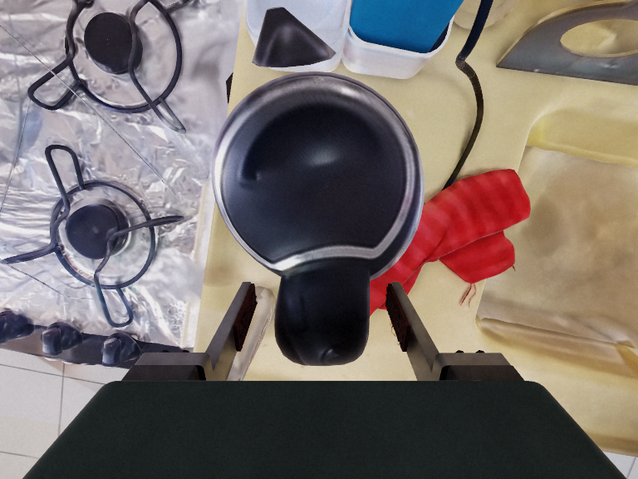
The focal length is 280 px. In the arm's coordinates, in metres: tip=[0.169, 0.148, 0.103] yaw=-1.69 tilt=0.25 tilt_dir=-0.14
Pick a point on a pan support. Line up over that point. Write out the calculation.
Pan support: at (62, 217)
Going straight down, the gripper lands at: (320, 283)
Offset right in the picture ≈ -0.311 m
Offset up in the picture ≈ 0.036 m
Picture right, in the arm's axes = (cos(yaw), sin(yaw)) = (cos(-1.69), sin(-1.69)) = (-0.119, -0.993)
Picture up, in the arm's axes = (-sin(yaw), cos(yaw)) = (0.993, -0.119)
Move = offset right × picture right + offset up × picture up = -0.311 × (-0.119, -0.993) + 0.036 × (0.993, -0.119) = (0.073, 0.305) m
Target = tip + move = (0.169, 0.148) + (0.073, 0.305) = (0.242, 0.453) m
Distance to move = √(0.073² + 0.305²) = 0.314 m
Lined up already (within 0.02 m)? 0.314 ≥ 0.02, so no
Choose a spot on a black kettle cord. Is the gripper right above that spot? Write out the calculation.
Black kettle cord: at (459, 62)
Going straight down, the gripper lands at: (320, 283)
Offset right in the picture ≈ 0.099 m
Offset up in the picture ≈ 0.155 m
Picture right, in the arm's axes = (cos(yaw), sin(yaw)) = (cos(-1.69), sin(-1.69)) = (-0.119, -0.993)
Picture up, in the arm's axes = (-sin(yaw), cos(yaw)) = (0.993, -0.119)
Move = offset right × picture right + offset up × picture up = 0.099 × (-0.119, -0.993) + 0.155 × (0.993, -0.119) = (0.142, -0.117) m
Target = tip + move = (0.169, 0.148) + (0.142, -0.117) = (0.311, 0.031) m
Distance to move = √(0.142² + (-0.117)²) = 0.184 m
Lined up (within 0.02 m)? 0.184 ≥ 0.02, so no
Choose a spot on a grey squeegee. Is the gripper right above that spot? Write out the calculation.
Grey squeegee: at (548, 51)
Going straight down, the gripper lands at: (320, 283)
Offset right in the picture ≈ 0.234 m
Offset up in the picture ≈ 0.207 m
Picture right, in the arm's axes = (cos(yaw), sin(yaw)) = (cos(-1.69), sin(-1.69)) = (-0.119, -0.993)
Picture up, in the arm's axes = (-sin(yaw), cos(yaw)) = (0.993, -0.119)
Move = offset right × picture right + offset up × picture up = 0.234 × (-0.119, -0.993) + 0.207 × (0.993, -0.119) = (0.178, -0.257) m
Target = tip + move = (0.169, 0.148) + (0.178, -0.257) = (0.347, -0.109) m
Distance to move = √(0.178² + (-0.257)²) = 0.313 m
Lined up (within 0.02 m)? 0.313 ≥ 0.02, so no
